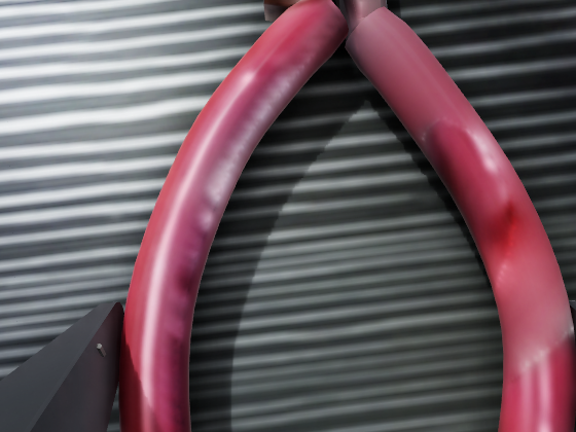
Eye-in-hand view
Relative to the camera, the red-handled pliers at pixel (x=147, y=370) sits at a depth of 6.5 cm.
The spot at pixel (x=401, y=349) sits 7.8 cm from the camera.
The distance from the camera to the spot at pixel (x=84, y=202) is 8.0 cm.
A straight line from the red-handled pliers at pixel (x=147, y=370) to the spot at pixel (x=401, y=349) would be 3.1 cm long.
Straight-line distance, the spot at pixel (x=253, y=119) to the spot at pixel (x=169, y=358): 2.7 cm.
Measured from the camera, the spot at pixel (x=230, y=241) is 7.9 cm away.
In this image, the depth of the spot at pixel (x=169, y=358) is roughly 6.6 cm.
